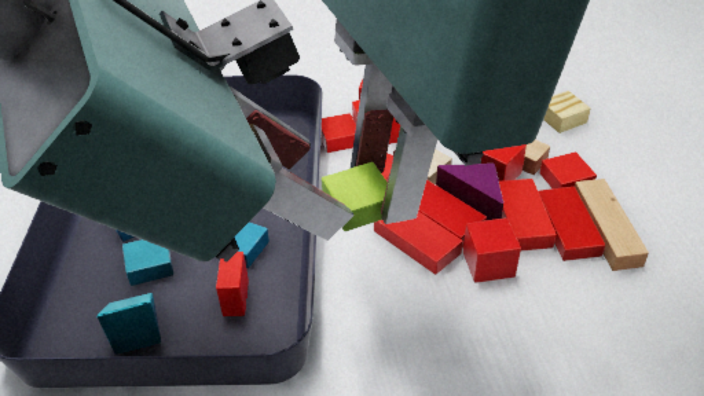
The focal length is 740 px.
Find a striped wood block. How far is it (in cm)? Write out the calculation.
Pixel: (572, 113)
Edges: (554, 129), (578, 98)
Size in pixels = √((578 − 554)² + (129 − 98)²) = 39 px
Real size ≈ 3.4 cm
Depth = focal length × real size ÷ size in pixels = 740 × 3.4 ÷ 39 = 64.5 cm
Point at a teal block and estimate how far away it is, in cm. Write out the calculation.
Pixel: (138, 318)
Edges: (103, 331), (156, 317)
Size in pixels = √((156 − 103)² + (331 − 317)²) = 55 px
Real size ≈ 3.1 cm
Depth = focal length × real size ÷ size in pixels = 740 × 3.1 ÷ 55 = 41.7 cm
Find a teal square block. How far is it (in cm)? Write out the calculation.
Pixel: (145, 264)
Edges: (125, 265), (170, 254)
Size in pixels = √((170 − 125)² + (265 − 254)²) = 46 px
Real size ≈ 3.0 cm
Depth = focal length × real size ÷ size in pixels = 740 × 3.0 ÷ 46 = 48.3 cm
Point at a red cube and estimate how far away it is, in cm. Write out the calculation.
Pixel: (492, 242)
Edges: (487, 220), (496, 280)
Size in pixels = √((496 − 487)² + (280 − 220)²) = 61 px
Real size ≈ 4.0 cm
Depth = focal length × real size ÷ size in pixels = 740 × 4.0 ÷ 61 = 48.5 cm
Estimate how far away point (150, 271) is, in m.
0.489
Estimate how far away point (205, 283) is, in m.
0.493
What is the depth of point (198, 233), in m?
0.245
